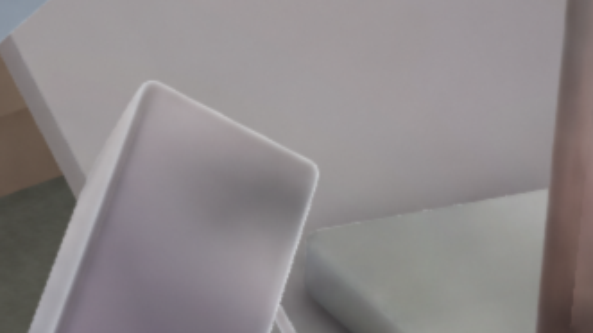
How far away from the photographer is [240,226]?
2.571ft

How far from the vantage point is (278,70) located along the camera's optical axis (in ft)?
5.630

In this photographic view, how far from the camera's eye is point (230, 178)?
0.791m

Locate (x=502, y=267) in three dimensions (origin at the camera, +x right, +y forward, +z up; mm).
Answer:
(69, 1607, -34)

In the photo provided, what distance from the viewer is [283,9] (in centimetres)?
174.2

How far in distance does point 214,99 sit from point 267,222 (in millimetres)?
917

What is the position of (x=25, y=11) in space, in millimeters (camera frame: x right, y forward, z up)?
(-59, 1050, 34)

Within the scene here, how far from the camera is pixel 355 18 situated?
68.49 inches

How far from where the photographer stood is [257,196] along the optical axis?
2.594 feet

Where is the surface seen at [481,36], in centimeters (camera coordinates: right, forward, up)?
(6.7, 173.5, 4.7)

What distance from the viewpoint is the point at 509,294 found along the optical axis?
1597mm

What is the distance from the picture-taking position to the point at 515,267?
1.607 metres

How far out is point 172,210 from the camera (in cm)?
77.9

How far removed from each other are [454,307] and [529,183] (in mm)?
98
